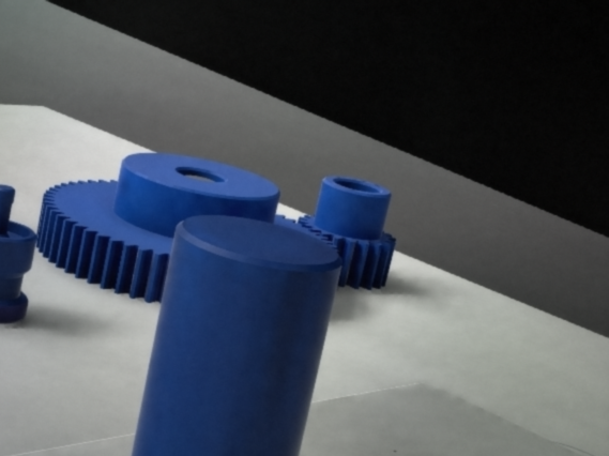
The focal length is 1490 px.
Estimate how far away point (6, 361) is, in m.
0.236
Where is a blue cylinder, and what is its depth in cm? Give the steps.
Pixel: (239, 359)
Edges: (150, 359), (313, 391)
Apparent span = sqrt((313 - 150)^2 + (391 - 359)^2) = 166 px
Actual span: about 1.6 cm
Depth = focal length * actual span / apparent span = 1490 * 1.6 / 166 = 14.4 cm
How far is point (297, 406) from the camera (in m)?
0.138
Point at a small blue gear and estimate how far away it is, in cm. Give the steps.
Pixel: (349, 216)
Edges: (298, 222), (395, 242)
Apparent span = sqrt((395 - 298)^2 + (242 - 222)^2) = 99 px
Actual span: about 2.2 cm
Depth = focal length * actual span / apparent span = 1490 * 2.2 / 99 = 33.1 cm
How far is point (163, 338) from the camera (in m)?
0.138
